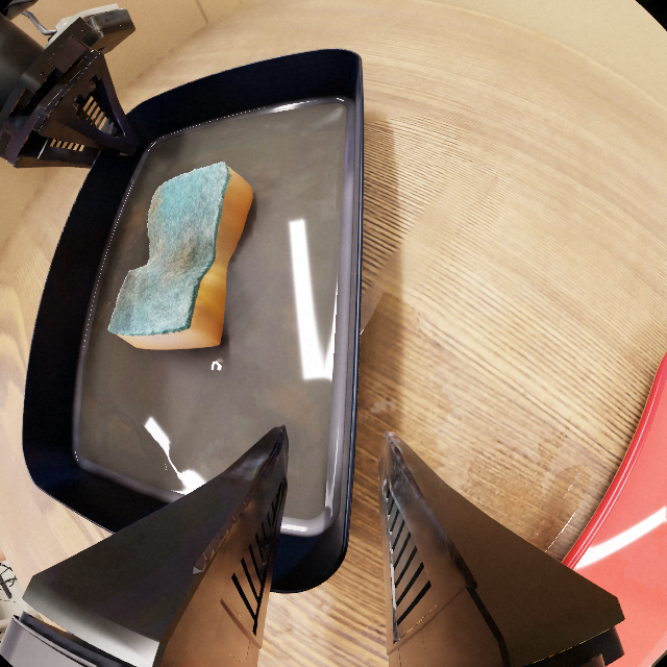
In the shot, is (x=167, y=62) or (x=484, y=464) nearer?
(x=484, y=464)

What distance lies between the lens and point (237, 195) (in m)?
0.15

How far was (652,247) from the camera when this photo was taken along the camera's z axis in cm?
12.0

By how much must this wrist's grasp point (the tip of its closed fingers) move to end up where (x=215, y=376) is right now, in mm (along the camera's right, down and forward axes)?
(-54, -14, 43)

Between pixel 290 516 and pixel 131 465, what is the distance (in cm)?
9.0

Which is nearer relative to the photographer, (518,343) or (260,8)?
(518,343)

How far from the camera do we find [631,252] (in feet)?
0.40

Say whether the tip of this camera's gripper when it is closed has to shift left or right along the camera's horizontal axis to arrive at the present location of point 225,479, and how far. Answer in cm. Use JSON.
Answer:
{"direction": "left", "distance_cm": 2.2}

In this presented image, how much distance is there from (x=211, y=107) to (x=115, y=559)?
0.25 m

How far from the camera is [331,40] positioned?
8.41 inches

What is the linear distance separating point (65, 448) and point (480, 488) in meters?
0.23

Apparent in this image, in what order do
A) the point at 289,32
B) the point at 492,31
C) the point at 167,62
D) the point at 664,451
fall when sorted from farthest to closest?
1. the point at 167,62
2. the point at 289,32
3. the point at 492,31
4. the point at 664,451

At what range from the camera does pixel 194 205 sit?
0.455 feet

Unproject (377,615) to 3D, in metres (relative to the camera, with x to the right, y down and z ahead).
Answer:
(0.020, 0.129, 0.105)

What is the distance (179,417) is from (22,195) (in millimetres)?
424

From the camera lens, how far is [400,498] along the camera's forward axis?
2.49 inches

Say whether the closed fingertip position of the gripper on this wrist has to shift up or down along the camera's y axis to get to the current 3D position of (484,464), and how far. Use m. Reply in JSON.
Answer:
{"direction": "down", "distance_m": 0.022}

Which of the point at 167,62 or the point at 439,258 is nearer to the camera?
the point at 439,258

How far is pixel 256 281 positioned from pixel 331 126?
10.9 cm

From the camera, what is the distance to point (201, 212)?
13.8 cm

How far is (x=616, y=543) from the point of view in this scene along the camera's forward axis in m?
0.09

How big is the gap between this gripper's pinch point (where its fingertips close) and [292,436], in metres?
0.04

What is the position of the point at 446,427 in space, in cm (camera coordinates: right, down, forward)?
(4.7, 3.9, 12.3)

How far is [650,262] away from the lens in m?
0.12

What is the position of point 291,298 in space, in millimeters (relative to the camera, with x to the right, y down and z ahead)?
(-19, -16, 141)

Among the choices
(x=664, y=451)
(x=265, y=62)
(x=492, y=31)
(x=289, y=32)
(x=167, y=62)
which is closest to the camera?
(x=664, y=451)

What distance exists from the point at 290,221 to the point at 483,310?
10.1cm
